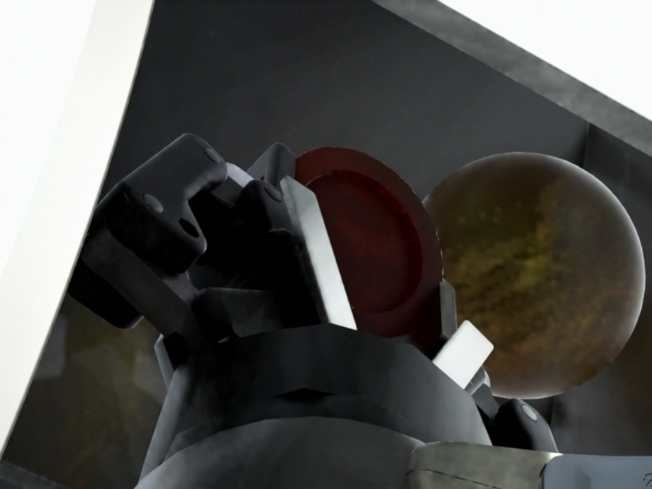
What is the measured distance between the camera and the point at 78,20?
34.0cm

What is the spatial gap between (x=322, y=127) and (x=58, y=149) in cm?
40.9

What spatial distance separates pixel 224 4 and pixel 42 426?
0.154m

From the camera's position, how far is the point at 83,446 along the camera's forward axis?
25.08 inches

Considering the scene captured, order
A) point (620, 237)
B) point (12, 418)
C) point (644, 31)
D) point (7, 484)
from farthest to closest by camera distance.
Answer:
point (7, 484), point (620, 237), point (644, 31), point (12, 418)

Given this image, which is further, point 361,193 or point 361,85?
point 361,85

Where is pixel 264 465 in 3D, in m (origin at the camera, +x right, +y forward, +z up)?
(-0.011, 0.441, -0.039)

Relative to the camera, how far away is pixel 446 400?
502mm

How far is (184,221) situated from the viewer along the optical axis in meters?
0.540

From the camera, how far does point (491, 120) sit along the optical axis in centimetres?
76.8

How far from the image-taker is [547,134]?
779 mm

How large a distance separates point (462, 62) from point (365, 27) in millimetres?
36

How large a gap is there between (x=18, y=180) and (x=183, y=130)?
377 millimetres

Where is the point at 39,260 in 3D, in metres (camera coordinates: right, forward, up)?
(-0.035, 0.311, -0.002)

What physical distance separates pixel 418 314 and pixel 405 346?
118mm

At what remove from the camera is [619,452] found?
0.692m

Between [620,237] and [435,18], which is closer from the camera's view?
[435,18]

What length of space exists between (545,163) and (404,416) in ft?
0.710

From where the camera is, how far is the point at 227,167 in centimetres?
59.8

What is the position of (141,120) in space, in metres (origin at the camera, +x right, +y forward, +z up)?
(-0.051, 0.691, 0.034)

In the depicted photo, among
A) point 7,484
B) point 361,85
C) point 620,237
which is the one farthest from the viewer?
point 7,484

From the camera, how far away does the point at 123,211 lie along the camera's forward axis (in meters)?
0.529

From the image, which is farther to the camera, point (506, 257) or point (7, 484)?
point (7, 484)
